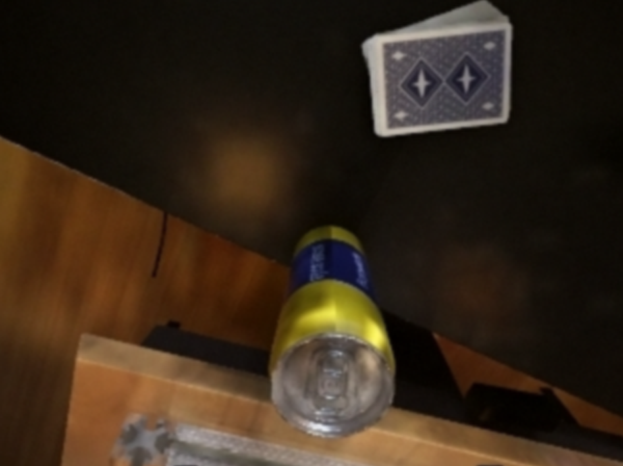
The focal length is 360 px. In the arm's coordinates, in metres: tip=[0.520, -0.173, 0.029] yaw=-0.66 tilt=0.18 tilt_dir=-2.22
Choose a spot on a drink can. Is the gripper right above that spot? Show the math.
Drink can: at (350, 349)
Going straight down, the gripper lands at: (334, 392)
Gap right in the image ≈ 0.006 m
Gap up in the image ≈ 0.020 m
Image right, in the arm's axes = (cos(yaw), sin(yaw)) = (cos(-0.66), sin(-0.66)) = (0.790, -0.613)
Image up, in the arm's axes = (-sin(yaw), cos(yaw)) = (0.613, 0.790)
Move = gap right × image right + gap up × image up = 0.006 × (0.790, -0.613) + 0.020 × (0.613, 0.790) = (0.017, 0.012) m
Target = tip + move = (0.520, -0.173) + (0.017, 0.012) = (0.537, -0.161) m
Length of the move = √(0.017² + 0.012²) = 0.021 m
Lined up (within 0.02 m)? 0.021 ≥ 0.02, so no
